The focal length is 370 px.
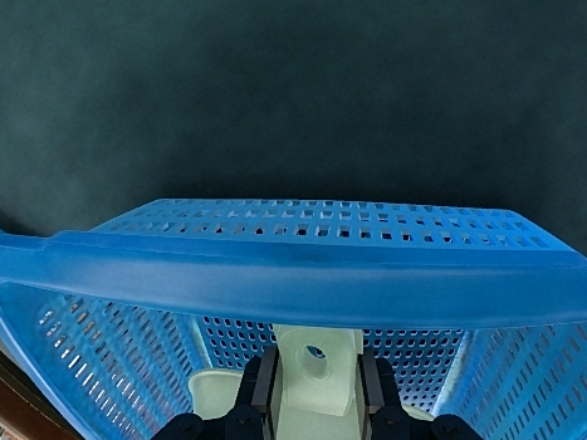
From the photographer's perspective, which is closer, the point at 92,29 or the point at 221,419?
the point at 221,419

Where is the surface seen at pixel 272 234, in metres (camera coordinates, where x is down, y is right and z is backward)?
(0.005, -0.007, -0.124)

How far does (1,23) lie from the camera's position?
150 mm

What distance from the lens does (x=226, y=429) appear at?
10.3 centimetres

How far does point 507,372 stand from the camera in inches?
6.92

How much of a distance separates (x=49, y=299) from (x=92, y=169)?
0.087 metres

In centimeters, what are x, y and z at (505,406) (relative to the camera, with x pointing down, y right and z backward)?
(11.2, 12.3, -17.4)

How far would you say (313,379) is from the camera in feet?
0.458

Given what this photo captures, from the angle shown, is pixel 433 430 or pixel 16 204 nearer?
pixel 433 430

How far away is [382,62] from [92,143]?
15.7 cm

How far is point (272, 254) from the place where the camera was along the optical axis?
2.87 inches

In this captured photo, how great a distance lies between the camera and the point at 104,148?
184mm

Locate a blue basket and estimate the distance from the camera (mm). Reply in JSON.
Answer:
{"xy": [451, 301], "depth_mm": 70}

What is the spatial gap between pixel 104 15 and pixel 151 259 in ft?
0.458

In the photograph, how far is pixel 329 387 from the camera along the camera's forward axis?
14.2cm

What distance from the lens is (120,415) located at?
179mm

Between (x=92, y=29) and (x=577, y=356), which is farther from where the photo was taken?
(x=92, y=29)

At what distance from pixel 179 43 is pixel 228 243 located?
4.59 inches
